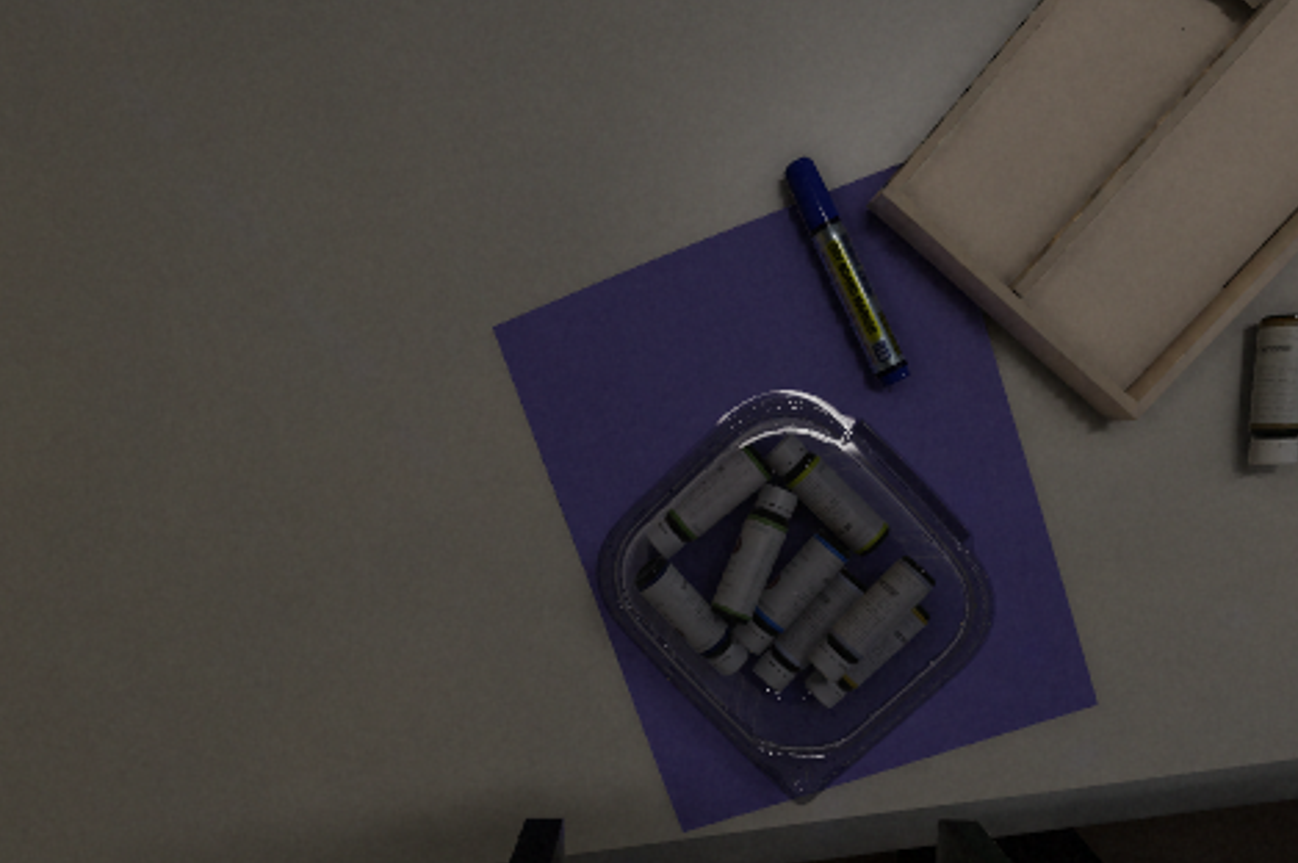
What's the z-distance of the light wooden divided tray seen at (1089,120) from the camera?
About 464 millimetres
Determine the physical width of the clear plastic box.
About 180 millimetres
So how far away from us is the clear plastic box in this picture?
About 444 millimetres
